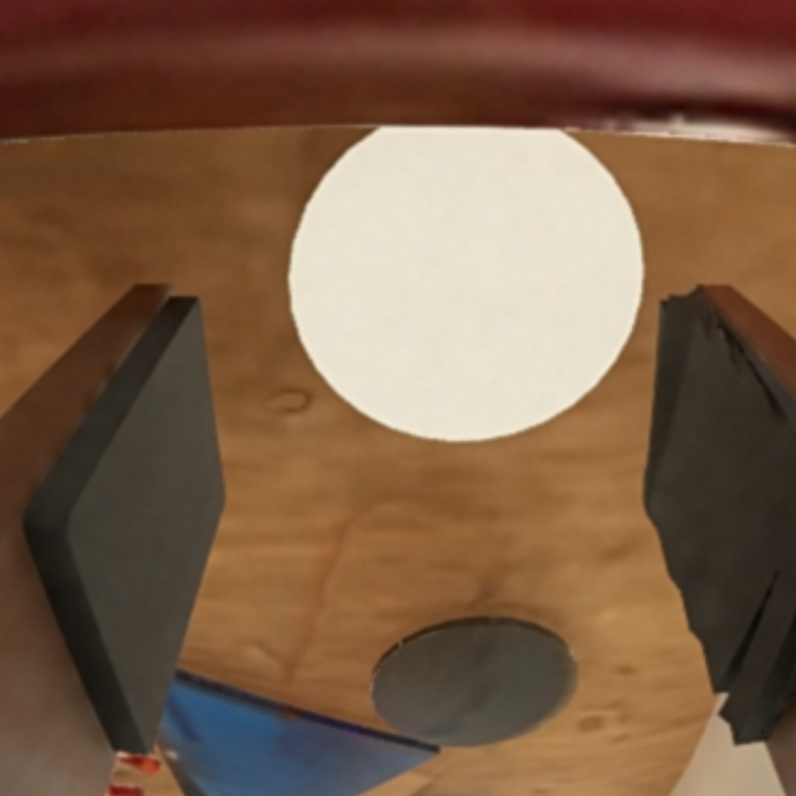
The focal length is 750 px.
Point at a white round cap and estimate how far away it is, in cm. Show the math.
Position in the image: (473, 280)
Opposite edges: (289, 284), (641, 284)
Apparent size = 641 - 289 = 352 px
Physical size ~ 4.1 cm
Distance = focal length * physical size / apparent size = 750 * 4.1 / 352 = 8.7 cm
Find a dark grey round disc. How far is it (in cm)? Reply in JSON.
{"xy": [446, 706], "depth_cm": 11.7}
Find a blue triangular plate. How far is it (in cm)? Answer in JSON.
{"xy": [238, 760], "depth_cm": 12.5}
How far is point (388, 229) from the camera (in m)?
0.082
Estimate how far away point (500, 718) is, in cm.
11.9
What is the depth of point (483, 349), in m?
0.087
